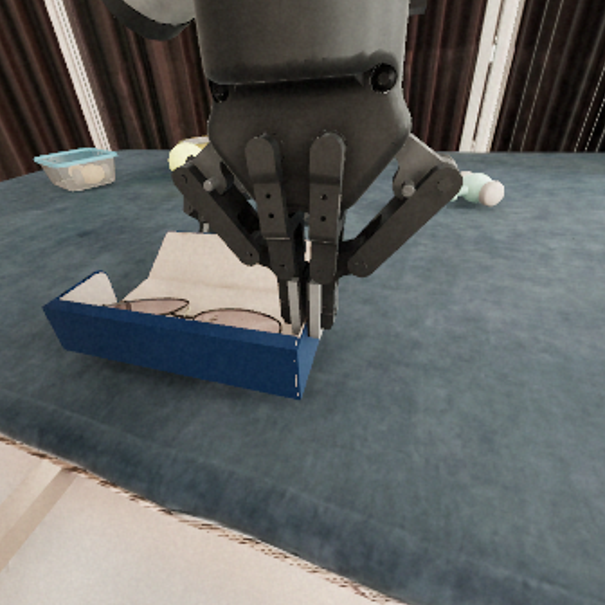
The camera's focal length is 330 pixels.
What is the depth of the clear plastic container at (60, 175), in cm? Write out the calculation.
True size ≈ 12.8 cm
Edges: (50, 178), (114, 171)
Size in pixels = √((114 − 50)² + (178 − 171)²) = 64 px
Distance from the camera = focal length × true size ÷ size in pixels = 330 × 12.8 ÷ 64 = 66.0 cm
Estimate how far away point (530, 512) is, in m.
0.145
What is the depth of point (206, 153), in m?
0.155
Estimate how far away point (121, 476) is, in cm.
17.4
